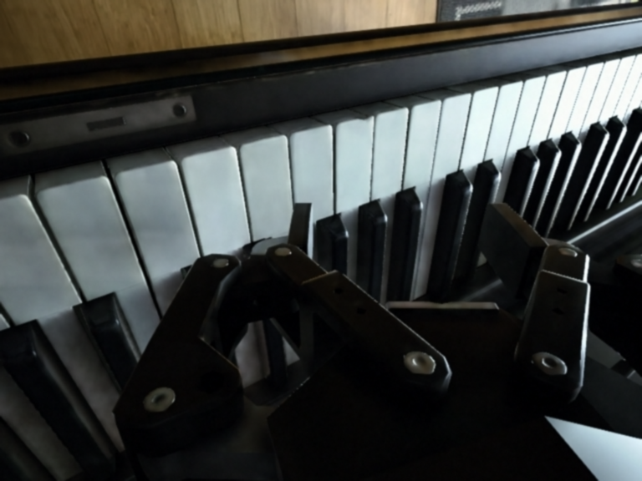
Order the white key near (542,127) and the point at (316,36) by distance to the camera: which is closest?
The point at (316,36)

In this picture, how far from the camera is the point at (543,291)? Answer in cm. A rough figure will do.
9 cm

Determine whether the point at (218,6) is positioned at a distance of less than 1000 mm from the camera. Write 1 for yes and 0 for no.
1

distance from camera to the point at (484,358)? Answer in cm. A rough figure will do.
8 cm

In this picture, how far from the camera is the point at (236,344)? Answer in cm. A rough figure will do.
12 cm

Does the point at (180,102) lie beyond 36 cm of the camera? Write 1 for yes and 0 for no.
0

